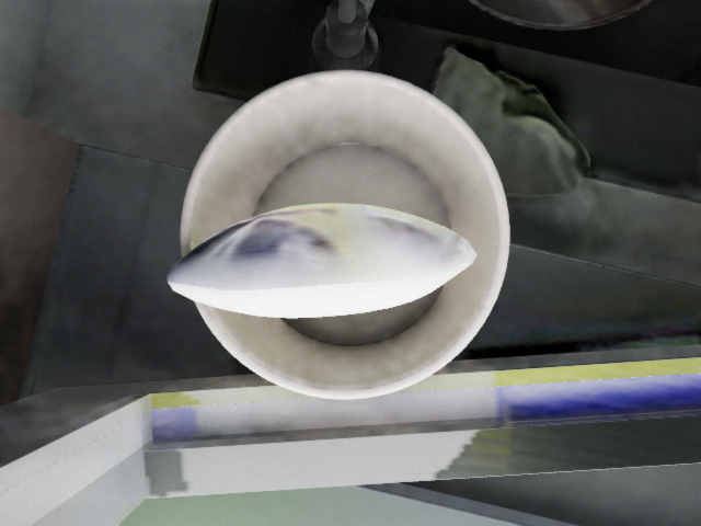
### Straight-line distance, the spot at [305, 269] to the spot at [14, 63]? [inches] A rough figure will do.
About 11 inches.

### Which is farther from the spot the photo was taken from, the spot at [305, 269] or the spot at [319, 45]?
The spot at [319, 45].

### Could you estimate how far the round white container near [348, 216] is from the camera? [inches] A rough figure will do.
About 15 inches.

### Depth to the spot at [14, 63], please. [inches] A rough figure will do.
About 22 inches.

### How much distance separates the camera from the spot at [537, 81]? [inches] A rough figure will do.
About 23 inches.

